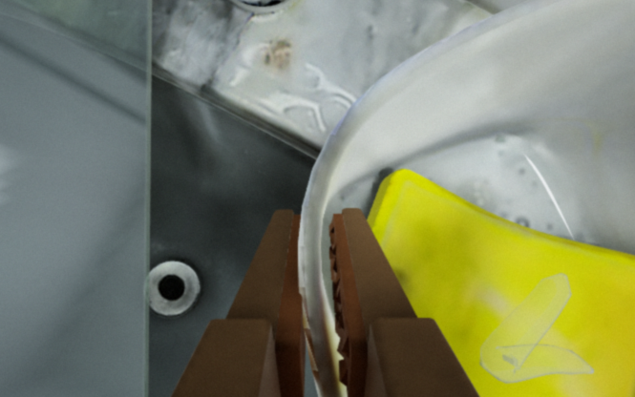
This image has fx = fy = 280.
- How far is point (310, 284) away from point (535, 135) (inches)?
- approx. 5.3 inches
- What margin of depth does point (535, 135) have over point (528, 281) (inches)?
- approx. 0.9 inches
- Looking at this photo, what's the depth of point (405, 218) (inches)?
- approx. 4.0 inches
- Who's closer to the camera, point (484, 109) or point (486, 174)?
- point (484, 109)
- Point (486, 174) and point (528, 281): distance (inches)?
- approx. 1.9 inches
